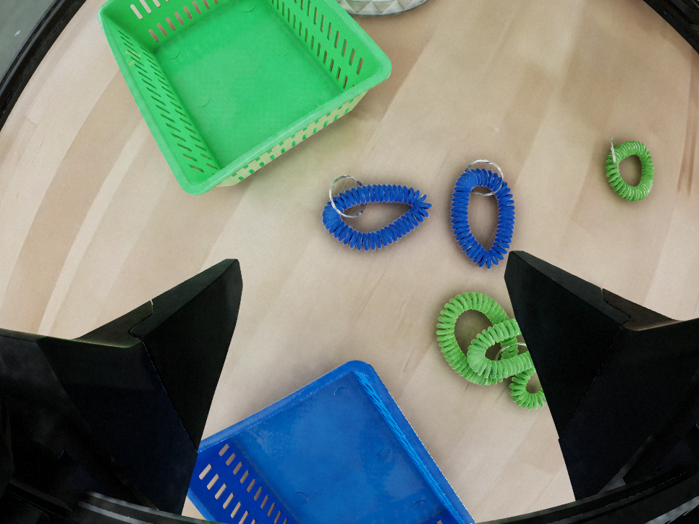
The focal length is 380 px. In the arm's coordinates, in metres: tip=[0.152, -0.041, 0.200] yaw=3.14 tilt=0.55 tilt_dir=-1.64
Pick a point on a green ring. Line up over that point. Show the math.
Green ring: pixel (449, 342)
Where the gripper would land: (357, 272)
Gap right in the picture ≈ 0.052 m
Gap up in the picture ≈ -0.041 m
Picture right, in the arm's axes = (cos(yaw), sin(yaw)) = (cos(3.14), sin(3.14)) = (-1.000, 0.002)
Picture up, in the arm's axes = (-sin(yaw), cos(yaw)) = (-0.002, -1.000)
Move = gap right × picture right + gap up × picture up = 0.052 × (-1.000, 0.002) + (-0.041) × (-0.002, -1.000) = (-0.052, 0.041) m
Target = tip + move = (0.152, -0.041) + (-0.052, 0.041) = (0.100, 0.000) m
Distance to move = √((-0.052)² + 0.041²) = 0.066 m
Lined up to begin with (within 0.02 m)? 0.066 ≥ 0.02, so no
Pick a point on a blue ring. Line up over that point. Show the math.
Blue ring: pixel (459, 210)
Where the gripper would land: (357, 272)
Gap right in the picture ≈ 0.062 m
Gap up in the picture ≈ 0.035 m
Picture right, in the arm's axes = (cos(yaw), sin(yaw)) = (cos(3.14), sin(3.14)) = (-1.000, 0.002)
Picture up, in the arm's axes = (-sin(yaw), cos(yaw)) = (-0.002, -1.000)
Move = gap right × picture right + gap up × picture up = 0.062 × (-1.000, 0.002) + 0.035 × (-0.002, -1.000) = (-0.062, -0.035) m
Target = tip + move = (0.152, -0.041) + (-0.062, -0.035) = (0.090, -0.076) m
Distance to move = √((-0.062)² + (-0.035)²) = 0.071 m
Lined up to begin with (within 0.02 m)? 0.071 ≥ 0.02, so no
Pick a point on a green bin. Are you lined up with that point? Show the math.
Green bin: pixel (231, 110)
Where the gripper would land: (357, 272)
Gap right in the picture ≈ -0.075 m
Gap up in the picture ≈ 0.102 m
Picture right, in the arm's axes = (cos(yaw), sin(yaw)) = (cos(3.14), sin(3.14)) = (-1.000, 0.002)
Picture up, in the arm's axes = (-sin(yaw), cos(yaw)) = (-0.002, -1.000)
Move = gap right × picture right + gap up × picture up = -0.075 × (-1.000, 0.002) + 0.102 × (-0.002, -1.000) = (0.075, -0.102) m
Target = tip + move = (0.152, -0.041) + (0.075, -0.102) = (0.227, -0.143) m
Distance to move = √(0.075² + (-0.102)²) = 0.127 m
Lined up (within 0.02 m)? 0.127 ≥ 0.02, so no
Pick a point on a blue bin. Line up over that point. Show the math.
Blue bin: pixel (346, 461)
Where the gripper would land: (357, 272)
Gap right in the picture ≈ -0.008 m
Gap up in the picture ≈ -0.116 m
Picture right, in the arm's axes = (cos(yaw), sin(yaw)) = (cos(3.14), sin(3.14)) = (-1.000, 0.002)
Picture up, in the arm's axes = (-sin(yaw), cos(yaw)) = (-0.002, -1.000)
Move = gap right × picture right + gap up × picture up = -0.008 × (-1.000, 0.002) + (-0.116) × (-0.002, -1.000) = (0.008, 0.116) m
Target = tip + move = (0.152, -0.041) + (0.008, 0.116) = (0.160, 0.075) m
Distance to move = √(0.008² + 0.116²) = 0.116 m
Lined up to begin with (within 0.02 m)? 0.116 ≥ 0.02, so no
